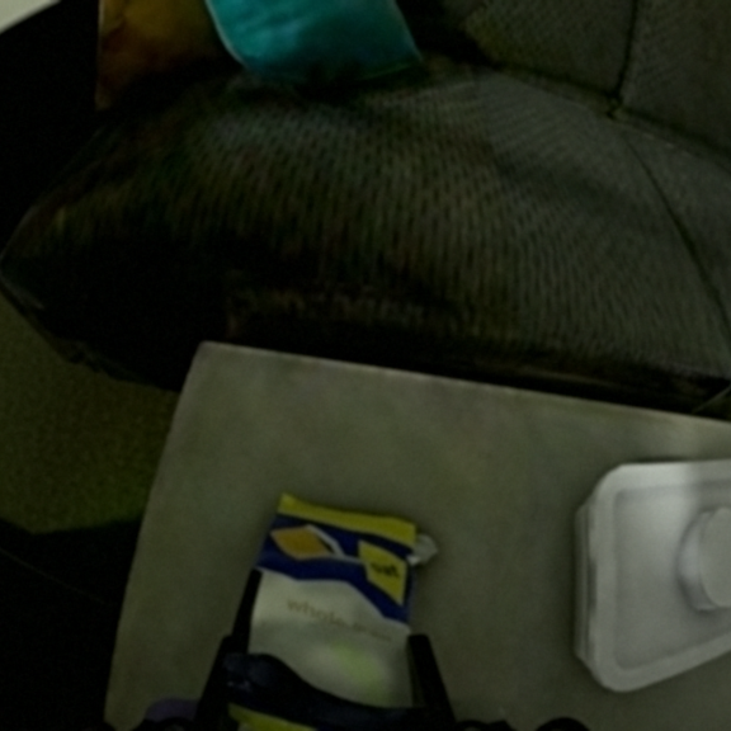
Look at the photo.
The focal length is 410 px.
Question: How far is the white container from where the fingertips are? Tell me briefly.
Answer: The straight-line distance between the gripper tips and the white container is 156 mm.

